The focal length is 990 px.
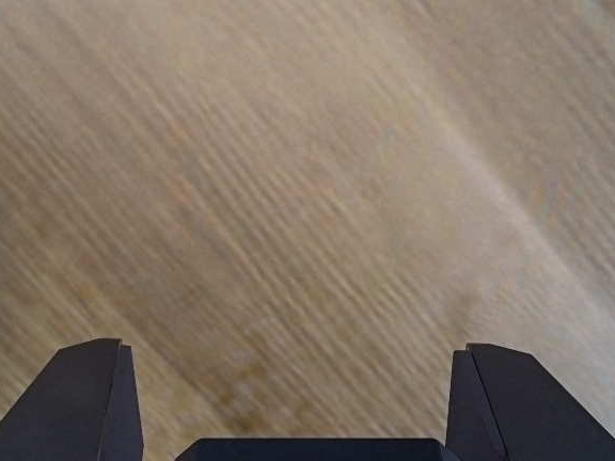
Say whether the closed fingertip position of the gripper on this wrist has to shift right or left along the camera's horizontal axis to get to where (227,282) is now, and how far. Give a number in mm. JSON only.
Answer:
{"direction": "left", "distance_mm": 24}

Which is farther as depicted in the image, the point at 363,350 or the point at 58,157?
the point at 363,350

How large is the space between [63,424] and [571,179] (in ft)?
0.74

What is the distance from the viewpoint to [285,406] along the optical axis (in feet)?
1.09

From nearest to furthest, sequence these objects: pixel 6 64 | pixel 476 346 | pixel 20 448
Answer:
pixel 20 448
pixel 476 346
pixel 6 64

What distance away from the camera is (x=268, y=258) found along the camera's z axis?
0.32 metres

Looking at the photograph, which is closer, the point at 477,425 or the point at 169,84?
the point at 477,425

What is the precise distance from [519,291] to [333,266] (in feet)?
0.21

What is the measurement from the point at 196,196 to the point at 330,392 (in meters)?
0.08

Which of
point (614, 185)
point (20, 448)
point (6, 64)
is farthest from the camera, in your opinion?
point (614, 185)

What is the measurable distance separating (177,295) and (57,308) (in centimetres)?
3.9

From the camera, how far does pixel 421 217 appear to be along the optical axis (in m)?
0.32

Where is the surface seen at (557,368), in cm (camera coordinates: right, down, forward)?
(8.5, 4.7, 34.0)

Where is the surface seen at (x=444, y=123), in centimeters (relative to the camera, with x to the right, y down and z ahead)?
(4.4, -3.4, 31.5)

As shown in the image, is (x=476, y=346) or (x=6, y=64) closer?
(x=476, y=346)

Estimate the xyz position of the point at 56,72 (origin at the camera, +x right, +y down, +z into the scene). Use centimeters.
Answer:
(-7.7, -4.9, 29.9)

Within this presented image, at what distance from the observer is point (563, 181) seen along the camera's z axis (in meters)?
0.32

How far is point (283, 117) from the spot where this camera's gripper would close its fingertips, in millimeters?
155

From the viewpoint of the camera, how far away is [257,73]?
0.30 meters

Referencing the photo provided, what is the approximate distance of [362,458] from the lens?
0.10 metres

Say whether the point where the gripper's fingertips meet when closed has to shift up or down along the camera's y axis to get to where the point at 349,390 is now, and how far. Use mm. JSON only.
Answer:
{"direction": "down", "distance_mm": 26}

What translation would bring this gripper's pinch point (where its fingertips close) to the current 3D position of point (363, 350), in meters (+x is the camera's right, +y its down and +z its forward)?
(0.021, 0.012, 0.163)

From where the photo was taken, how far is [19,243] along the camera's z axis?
31.1cm

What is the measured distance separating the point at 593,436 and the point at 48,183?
8.37 inches

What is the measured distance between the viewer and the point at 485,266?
328mm

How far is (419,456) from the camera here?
0.10 m
